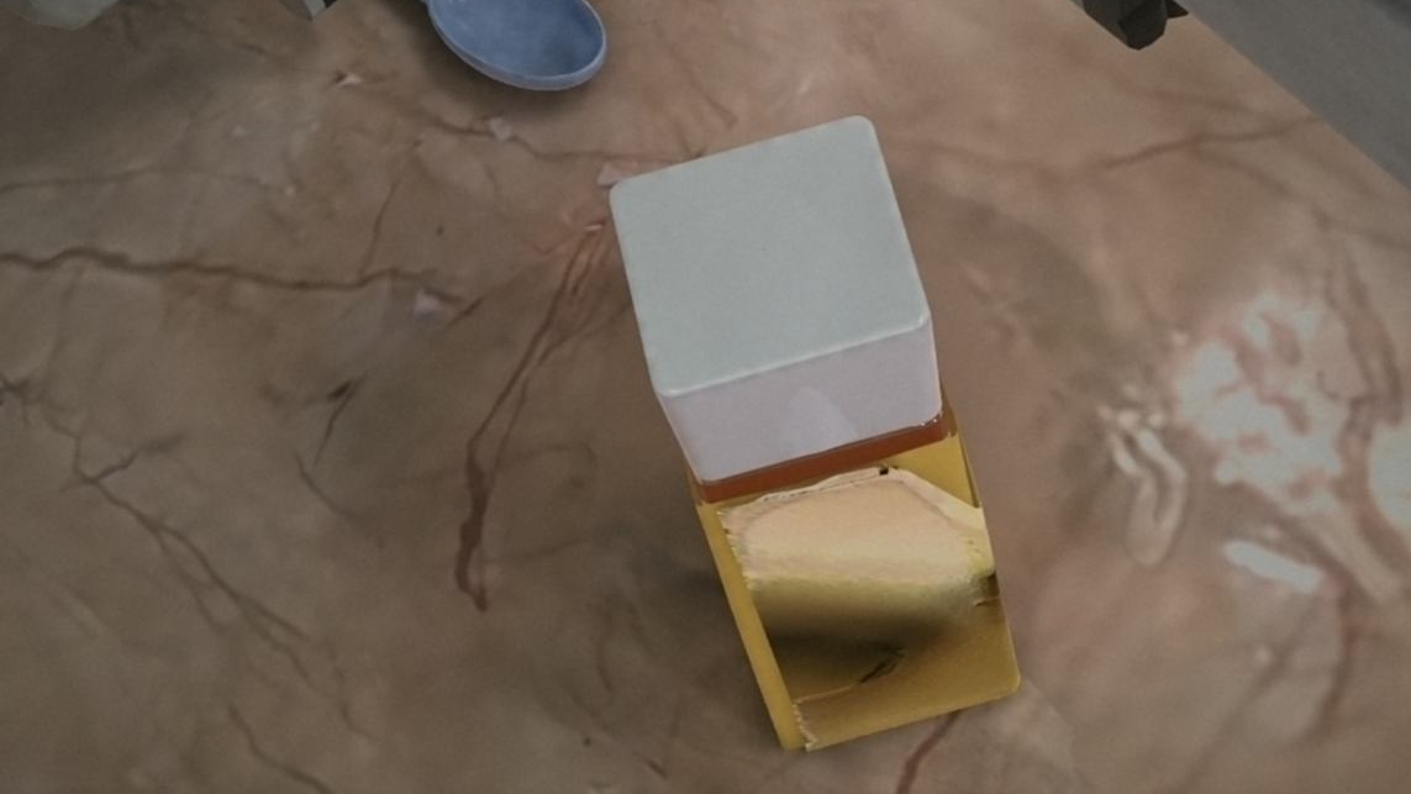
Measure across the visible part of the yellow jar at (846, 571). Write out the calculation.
Actual span ~ 5.6 cm
Edge pixels: (730, 608), (986, 527)
Span in the image = sqrt((986 - 730)**2 + (608 - 527)**2) = 269 px
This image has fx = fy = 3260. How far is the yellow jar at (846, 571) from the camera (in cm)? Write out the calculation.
Depth = focal length * actual span / span in the image = 3260 * 5.6 / 269 = 67.9 cm
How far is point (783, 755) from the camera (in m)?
0.729
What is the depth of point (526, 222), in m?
0.833
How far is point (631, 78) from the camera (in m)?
0.857
